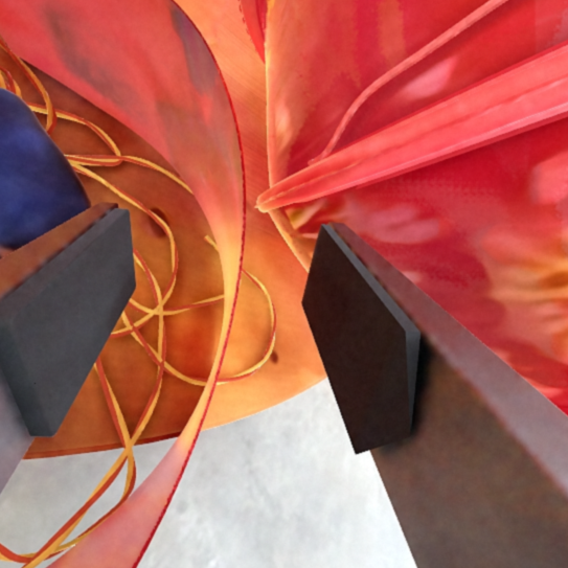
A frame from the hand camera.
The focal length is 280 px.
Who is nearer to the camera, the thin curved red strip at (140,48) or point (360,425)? point (360,425)
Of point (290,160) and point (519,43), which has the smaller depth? point (519,43)
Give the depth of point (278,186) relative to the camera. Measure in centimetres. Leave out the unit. 14
